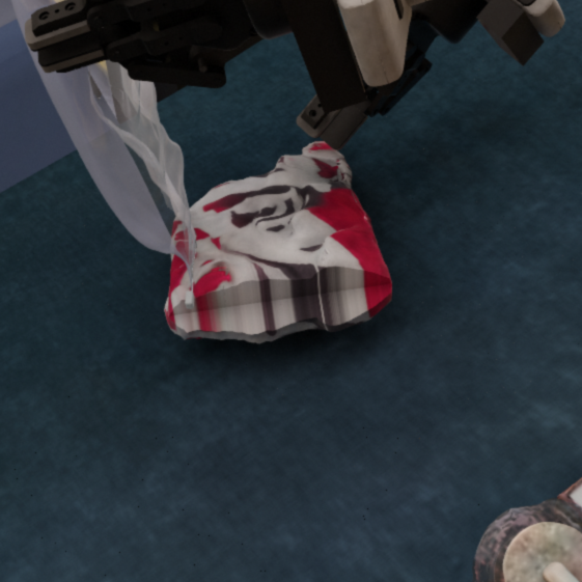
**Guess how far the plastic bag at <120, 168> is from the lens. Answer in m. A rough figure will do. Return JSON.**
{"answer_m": 0.93}

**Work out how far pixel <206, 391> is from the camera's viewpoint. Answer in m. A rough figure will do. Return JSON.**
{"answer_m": 1.07}

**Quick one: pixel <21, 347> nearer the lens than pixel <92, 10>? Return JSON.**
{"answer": false}

